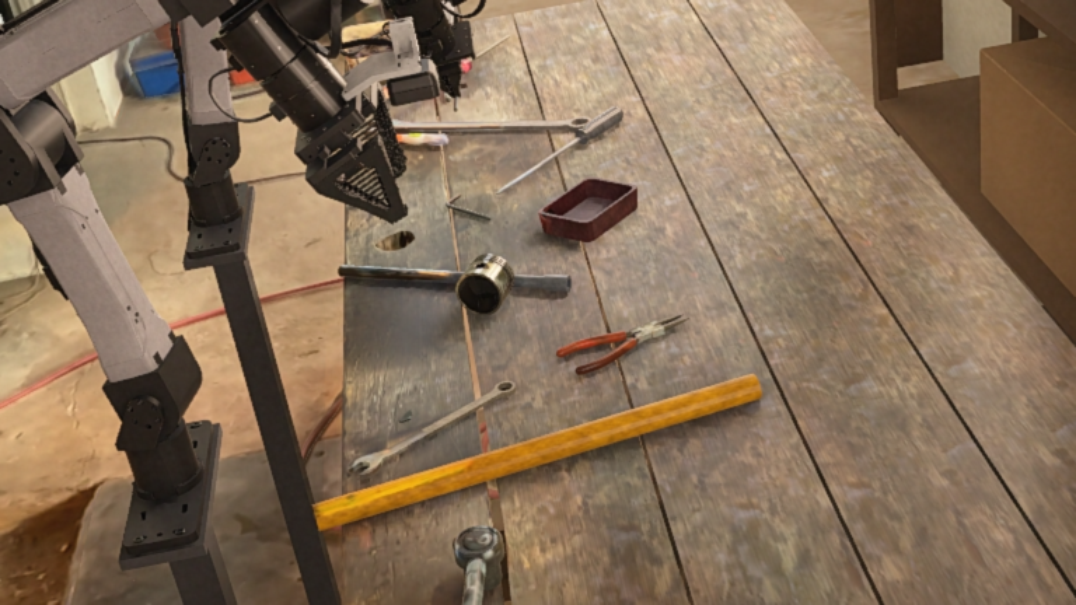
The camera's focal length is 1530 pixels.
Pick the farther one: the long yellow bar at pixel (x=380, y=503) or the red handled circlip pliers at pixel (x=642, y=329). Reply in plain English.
Of the long yellow bar at pixel (x=380, y=503) and the red handled circlip pliers at pixel (x=642, y=329), the more remote from the camera is the red handled circlip pliers.

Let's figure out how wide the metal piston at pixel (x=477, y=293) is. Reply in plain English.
In reality, the metal piston at pixel (x=477, y=293) is 0.05 m wide.

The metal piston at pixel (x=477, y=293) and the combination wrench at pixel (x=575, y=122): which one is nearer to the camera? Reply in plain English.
Between the metal piston at pixel (x=477, y=293) and the combination wrench at pixel (x=575, y=122), the lens is nearest to the metal piston.

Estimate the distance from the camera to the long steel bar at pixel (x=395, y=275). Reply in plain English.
The depth at the long steel bar at pixel (x=395, y=275) is 1.81 m.

